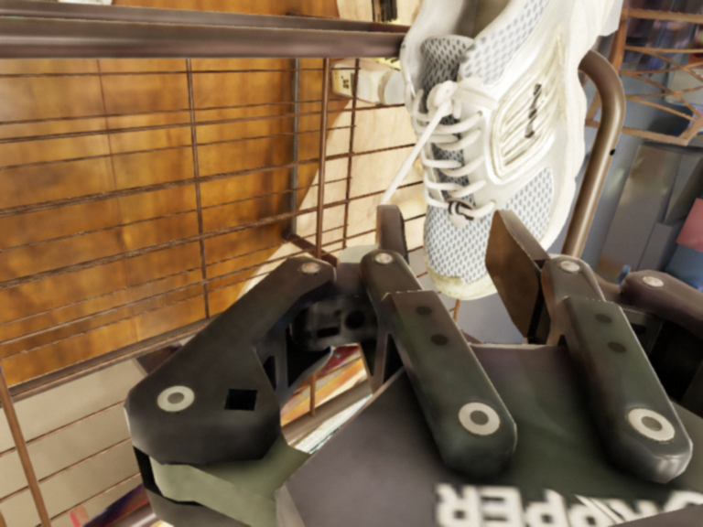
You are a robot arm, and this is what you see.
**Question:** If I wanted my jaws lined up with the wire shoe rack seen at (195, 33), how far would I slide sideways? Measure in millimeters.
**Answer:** Compared with the fingertips, the wire shoe rack seen at (195, 33) sits off to the side by 101mm left.

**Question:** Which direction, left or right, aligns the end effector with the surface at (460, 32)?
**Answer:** Aligning the TCP with the surface at (460, 32) requires a shift to the right.

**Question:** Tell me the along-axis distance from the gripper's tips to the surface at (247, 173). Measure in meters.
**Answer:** The forward distance from the fingertips along the gripper's pointing direction to the surface at (247, 173) is 0.112m.

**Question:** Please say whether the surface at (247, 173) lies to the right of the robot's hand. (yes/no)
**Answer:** No.

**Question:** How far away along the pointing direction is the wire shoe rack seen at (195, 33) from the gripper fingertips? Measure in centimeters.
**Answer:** Only counting the approach direction, the wire shoe rack seen at (195, 33) is forward of the fingertip plane by 8.8cm.

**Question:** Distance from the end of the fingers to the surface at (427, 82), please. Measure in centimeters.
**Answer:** From the end effector fingertips to the surface at (427, 82) it is 15.2cm.

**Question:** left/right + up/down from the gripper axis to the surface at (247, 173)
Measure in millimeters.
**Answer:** In the gripper's own frame, pointing the fingers straight at the surface at (247, 173) calls for a shift of 90mm left and 15mm down.

